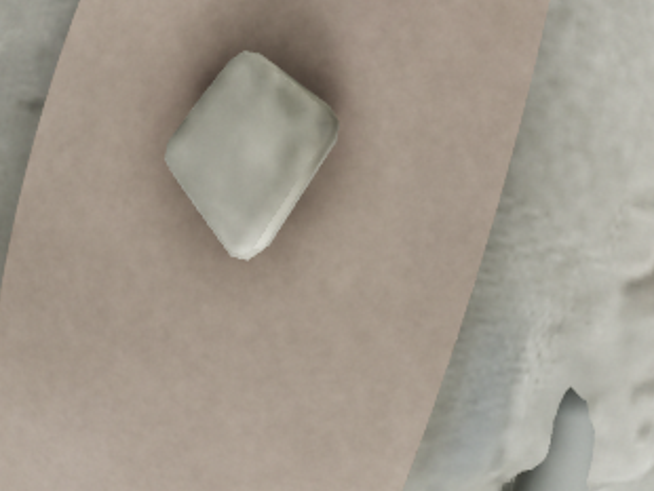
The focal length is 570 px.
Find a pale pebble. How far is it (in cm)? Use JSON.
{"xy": [252, 112], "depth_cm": 9.2}
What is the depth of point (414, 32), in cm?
10.9
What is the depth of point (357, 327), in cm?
11.1
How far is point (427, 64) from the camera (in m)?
0.109
